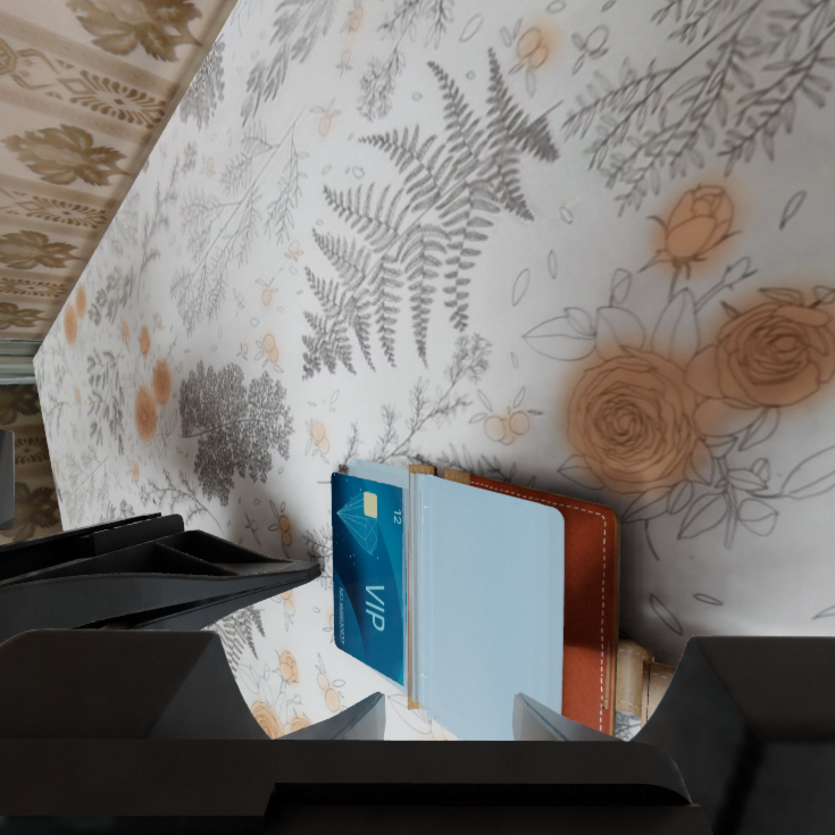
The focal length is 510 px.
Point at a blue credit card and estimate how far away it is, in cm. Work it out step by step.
Position in the image: (357, 609)
Edges: (366, 479), (370, 666)
Size in the image = sqrt((370 - 366)^2 + (666 - 479)^2) = 187 px
Actual size ≈ 8.5 cm
Depth = focal length * actual size / size in the image = 510 * 8.5 / 187 = 23.2 cm
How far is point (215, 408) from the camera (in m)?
0.31
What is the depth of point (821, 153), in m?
0.12
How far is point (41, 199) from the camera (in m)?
0.41
